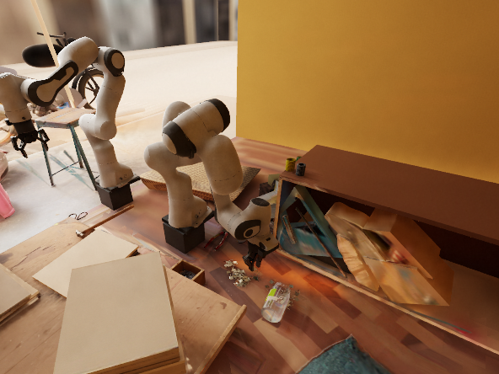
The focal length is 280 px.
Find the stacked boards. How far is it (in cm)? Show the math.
Location: (124, 304)
Opposite edges: (61, 327), (170, 305)
Span in the image = √((170 − 61)² + (327 − 305)²) = 111 px
Real span ≈ 25.0 cm
Depth = focal length × real span / span in the image = 280 × 25.0 / 111 = 63.1 cm
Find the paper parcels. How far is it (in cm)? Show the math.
Location: (356, 243)
Opposite edges: (340, 202), (378, 287)
Span in the image = √((378 − 340)² + (287 − 202)²) = 93 px
Real span ≈ 36.4 cm
Depth = focal length × real span / span in the image = 280 × 36.4 / 93 = 109.6 cm
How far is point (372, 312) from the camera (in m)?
1.047
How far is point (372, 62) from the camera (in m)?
1.791
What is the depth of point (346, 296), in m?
1.115
